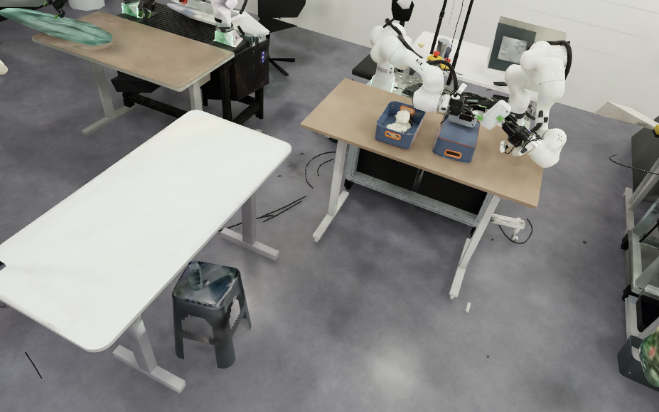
* **measured depth of point (x=475, y=213):** 301 cm
* **closer to camera (point (x=558, y=134) vs point (x=636, y=280)):** Point (x=558, y=134)
* **depth of the white box seen at (x=487, y=122):** 208 cm
* **sensor-to-blue basket seen at (x=462, y=137) distance:** 219 cm
